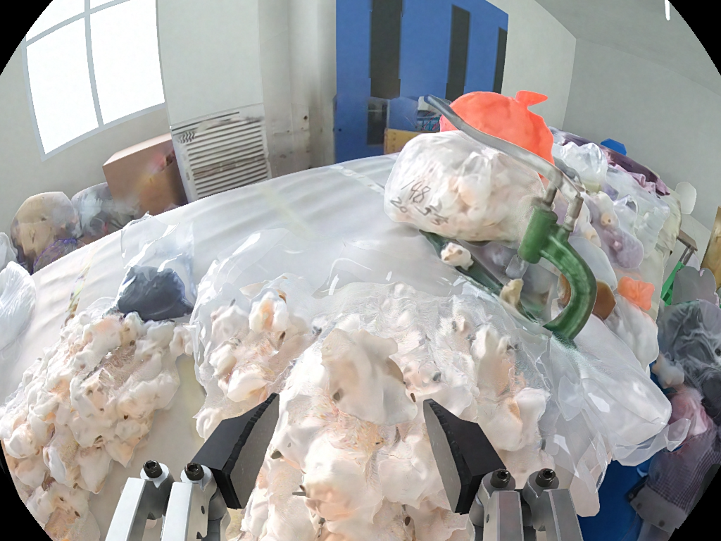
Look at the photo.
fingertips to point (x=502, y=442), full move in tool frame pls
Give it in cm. right by 12 centimeters, down by 9 centimeters, forward by 5 centimeters
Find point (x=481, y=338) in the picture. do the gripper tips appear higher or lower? lower
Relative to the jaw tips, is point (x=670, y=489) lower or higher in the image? lower
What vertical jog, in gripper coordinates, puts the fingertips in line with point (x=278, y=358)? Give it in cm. down by 5 centimeters
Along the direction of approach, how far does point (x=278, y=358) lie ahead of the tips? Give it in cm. 17 centimeters
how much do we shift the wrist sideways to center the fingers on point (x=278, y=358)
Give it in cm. left by 9 centimeters
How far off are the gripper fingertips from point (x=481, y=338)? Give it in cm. 20 centimeters
